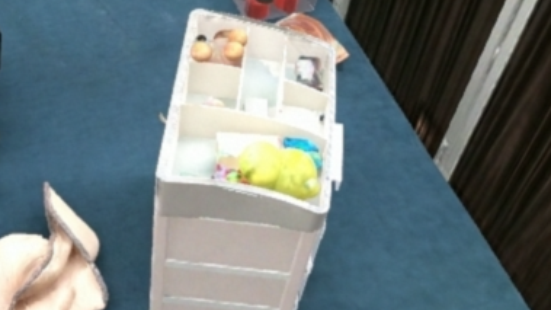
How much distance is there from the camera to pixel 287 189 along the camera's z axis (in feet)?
1.99

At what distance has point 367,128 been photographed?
1.00 m

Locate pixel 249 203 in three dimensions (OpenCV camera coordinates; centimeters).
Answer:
(-2.1, 3.8, 60.2)

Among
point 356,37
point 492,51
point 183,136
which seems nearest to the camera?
point 183,136

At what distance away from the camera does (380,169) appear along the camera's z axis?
95.2 centimetres

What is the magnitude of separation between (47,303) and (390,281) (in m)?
0.37

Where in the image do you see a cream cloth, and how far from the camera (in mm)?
(15, 269), 744 mm

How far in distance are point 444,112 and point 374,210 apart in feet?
2.85

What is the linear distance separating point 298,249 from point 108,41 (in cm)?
52.3

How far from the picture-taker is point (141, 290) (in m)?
0.80

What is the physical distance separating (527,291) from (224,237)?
116.4cm

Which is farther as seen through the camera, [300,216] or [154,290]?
[154,290]

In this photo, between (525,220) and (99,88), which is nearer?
(99,88)

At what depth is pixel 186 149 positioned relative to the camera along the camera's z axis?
66.4 cm

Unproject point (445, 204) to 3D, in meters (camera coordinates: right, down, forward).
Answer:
(0.205, 0.060, 0.928)

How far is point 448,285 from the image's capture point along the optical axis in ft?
2.79

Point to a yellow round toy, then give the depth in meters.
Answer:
(298,176), 0.603 meters

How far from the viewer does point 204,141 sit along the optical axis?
0.67m

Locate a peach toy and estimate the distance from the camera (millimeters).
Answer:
(231, 54), 683 millimeters

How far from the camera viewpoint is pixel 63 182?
875 millimetres

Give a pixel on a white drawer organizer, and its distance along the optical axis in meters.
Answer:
[243,284], 0.692 meters
